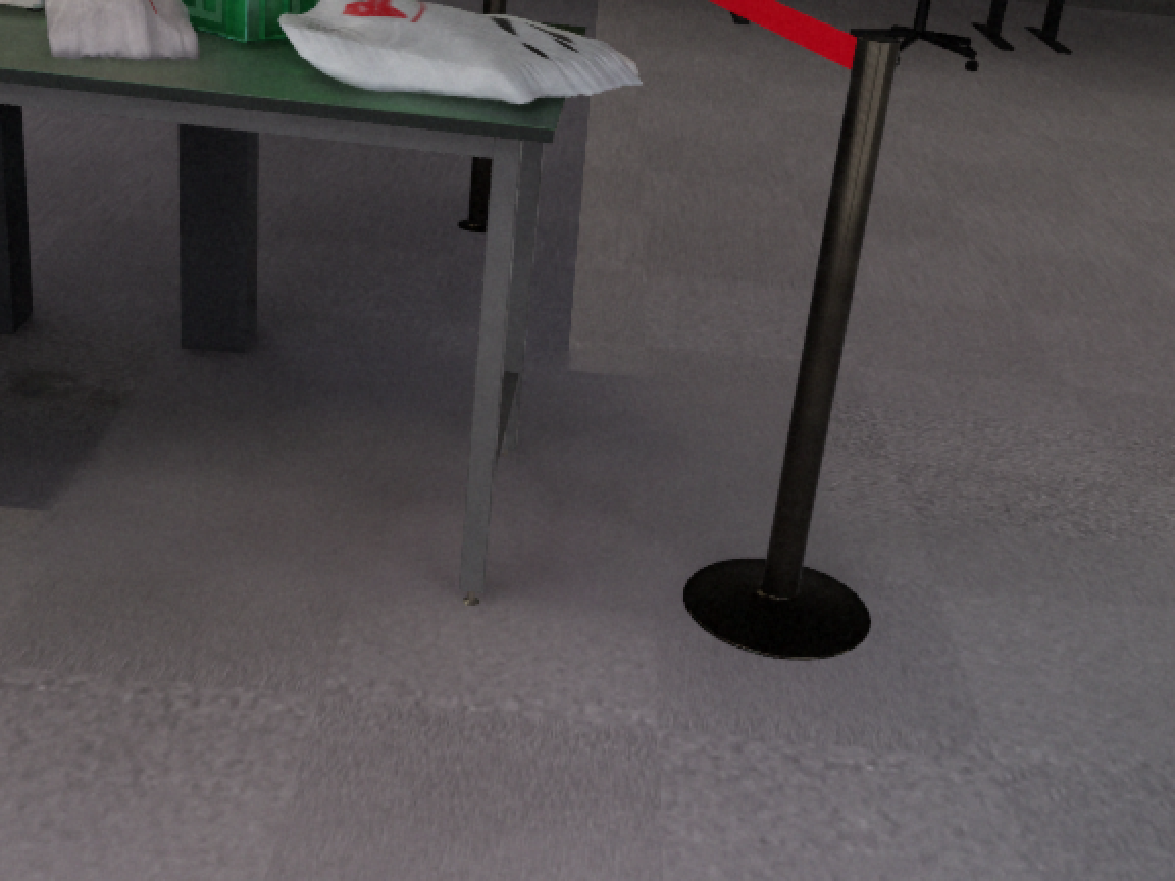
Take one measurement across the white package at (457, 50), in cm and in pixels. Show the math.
Real size: about 53.8 cm
Endpoints: (288, 36), (627, 66)
Size in the image = sqrt((627 - 288)^2 + (66 - 36)^2) = 340 px
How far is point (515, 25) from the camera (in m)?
2.395
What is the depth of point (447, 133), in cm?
218.7
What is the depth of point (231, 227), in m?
3.223
